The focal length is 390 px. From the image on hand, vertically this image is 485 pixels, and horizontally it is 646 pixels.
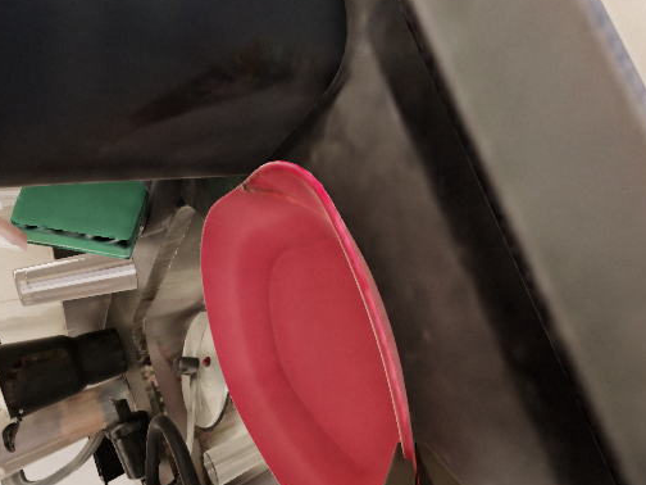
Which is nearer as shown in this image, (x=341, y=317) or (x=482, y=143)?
(x=482, y=143)

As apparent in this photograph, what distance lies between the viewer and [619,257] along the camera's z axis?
0.074 meters

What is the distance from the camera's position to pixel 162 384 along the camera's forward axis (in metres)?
0.740

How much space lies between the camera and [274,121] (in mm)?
178

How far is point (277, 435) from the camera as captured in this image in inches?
8.70

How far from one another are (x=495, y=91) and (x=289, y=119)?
0.340 ft

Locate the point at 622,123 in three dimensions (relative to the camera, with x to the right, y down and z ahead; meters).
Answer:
(0.059, -0.023, 0.072)

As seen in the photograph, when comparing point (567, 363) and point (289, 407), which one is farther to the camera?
point (289, 407)

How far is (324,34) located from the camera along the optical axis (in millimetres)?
145

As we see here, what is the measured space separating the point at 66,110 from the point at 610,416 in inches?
6.96

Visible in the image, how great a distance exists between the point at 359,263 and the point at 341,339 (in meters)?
0.071

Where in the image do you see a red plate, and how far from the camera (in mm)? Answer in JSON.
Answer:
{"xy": [262, 259], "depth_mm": 217}

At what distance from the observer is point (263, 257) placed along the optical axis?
0.215 meters

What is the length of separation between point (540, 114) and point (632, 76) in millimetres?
18

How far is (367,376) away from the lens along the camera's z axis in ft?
0.511

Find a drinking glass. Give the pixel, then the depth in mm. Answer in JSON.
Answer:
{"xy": [222, 471], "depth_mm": 615}

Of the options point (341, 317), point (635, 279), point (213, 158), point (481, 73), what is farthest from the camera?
point (213, 158)

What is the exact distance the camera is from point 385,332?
0.339 ft

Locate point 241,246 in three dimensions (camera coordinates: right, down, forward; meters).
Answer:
(-0.040, 0.004, 0.214)
